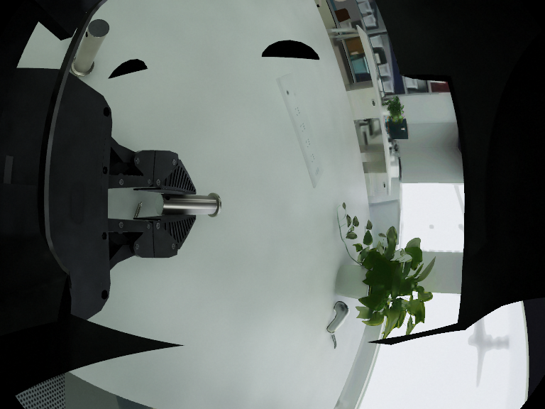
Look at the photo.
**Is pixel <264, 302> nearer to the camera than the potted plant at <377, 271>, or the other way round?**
Pixel <264, 302>.

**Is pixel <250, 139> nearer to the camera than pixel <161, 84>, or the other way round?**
Pixel <161, 84>.

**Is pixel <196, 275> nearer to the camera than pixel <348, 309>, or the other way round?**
Pixel <196, 275>.

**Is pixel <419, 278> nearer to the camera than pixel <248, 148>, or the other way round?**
Pixel <248, 148>.

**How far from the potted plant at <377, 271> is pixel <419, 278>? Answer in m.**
0.175 m.

